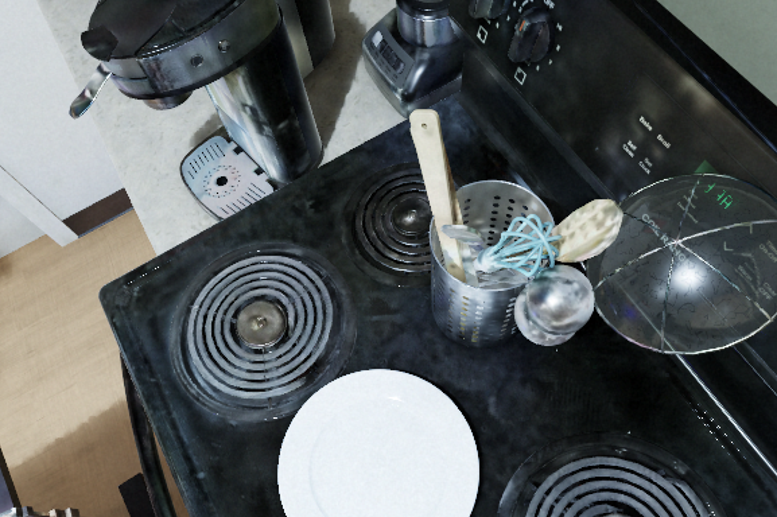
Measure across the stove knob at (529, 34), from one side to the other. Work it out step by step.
True size ≈ 4.0 cm
Edges: (515, 30), (554, 43)
Size in pixels = √((554 − 515)² + (43 − 30)²) = 41 px
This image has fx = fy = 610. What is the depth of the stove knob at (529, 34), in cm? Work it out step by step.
Distance from the camera = focal length × true size ÷ size in pixels = 610 × 4.0 ÷ 41 = 59.5 cm
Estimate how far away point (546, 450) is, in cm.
67.8
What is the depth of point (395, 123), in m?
0.93
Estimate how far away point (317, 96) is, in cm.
96.3
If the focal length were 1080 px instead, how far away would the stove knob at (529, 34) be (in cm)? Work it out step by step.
Distance from the camera = focal length × true size ÷ size in pixels = 1080 × 4.0 ÷ 41 = 105.4 cm
